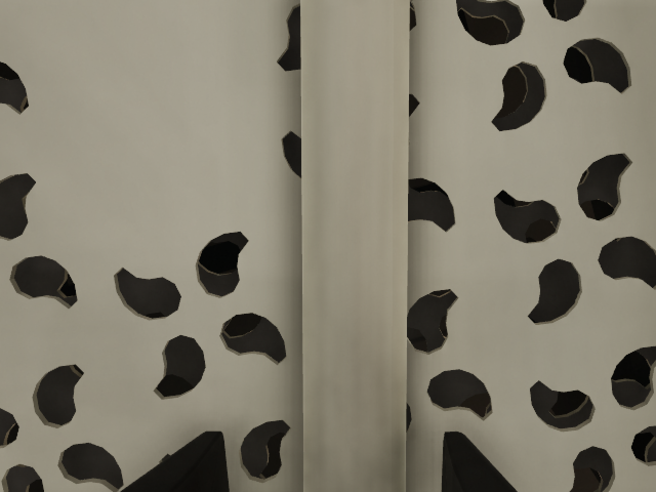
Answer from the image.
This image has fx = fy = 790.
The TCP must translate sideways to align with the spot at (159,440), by 1.2 inches left.
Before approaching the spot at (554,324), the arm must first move 1.4 inches right and 0.7 inches up.
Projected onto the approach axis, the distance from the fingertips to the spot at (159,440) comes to 0.4 inches.
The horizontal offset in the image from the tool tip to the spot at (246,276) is 0.6 inches left.
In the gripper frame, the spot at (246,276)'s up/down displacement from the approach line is 1.0 inches up.
